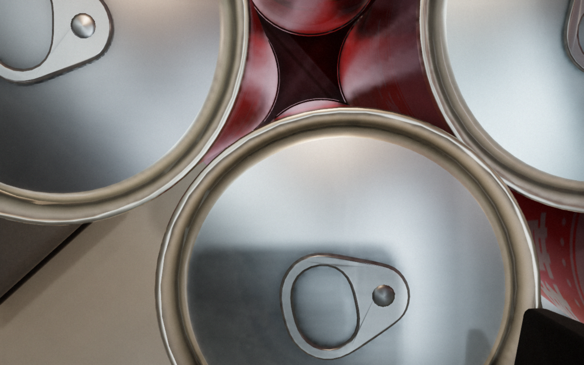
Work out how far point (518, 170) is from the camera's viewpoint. Depth: 4.6 inches.
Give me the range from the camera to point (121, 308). The camera is 50.4 inches from point (121, 308).
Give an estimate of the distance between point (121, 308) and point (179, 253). Around 49.3 inches, point to point.
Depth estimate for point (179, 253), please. 4.6 inches, roughly.
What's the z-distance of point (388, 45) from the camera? Depth: 5.8 inches.
